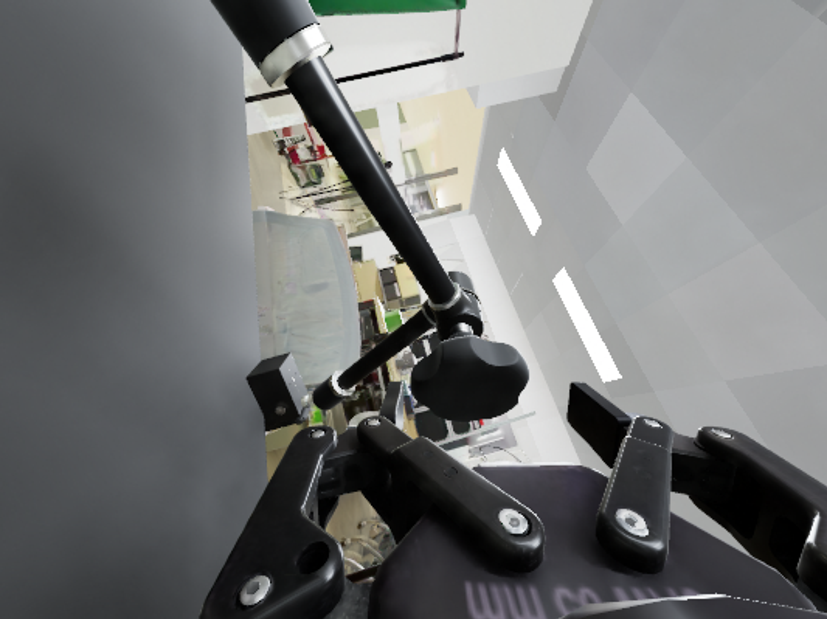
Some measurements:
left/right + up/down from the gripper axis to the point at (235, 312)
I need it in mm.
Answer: Aligning the claw with the point at (235, 312) in the gripper's frame takes 239 mm to the left and 14 mm up.
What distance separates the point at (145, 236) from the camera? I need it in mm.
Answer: The camera is separated from the point at (145, 236) by 225 mm.
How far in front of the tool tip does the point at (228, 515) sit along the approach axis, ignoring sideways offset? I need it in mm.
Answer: In the gripper's forward direction, the gap from the tips to the point at (228, 515) measures 47 mm.
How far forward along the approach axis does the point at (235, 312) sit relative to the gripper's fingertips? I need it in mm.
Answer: For the fingertips to be even with the point at (235, 312), the arm must advance 158 mm.
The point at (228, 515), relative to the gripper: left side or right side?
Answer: The lateral correction needed for the point at (228, 515) is to the left.
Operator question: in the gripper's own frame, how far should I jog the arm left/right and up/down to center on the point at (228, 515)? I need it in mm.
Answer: The alignment correction needed for the point at (228, 515) in the gripper's own frame is 189 mm to the left and 133 mm down.
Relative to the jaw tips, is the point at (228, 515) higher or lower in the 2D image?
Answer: In the 2D image, the point at (228, 515) appears lower than the jaw tips.
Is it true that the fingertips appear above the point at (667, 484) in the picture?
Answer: Yes.
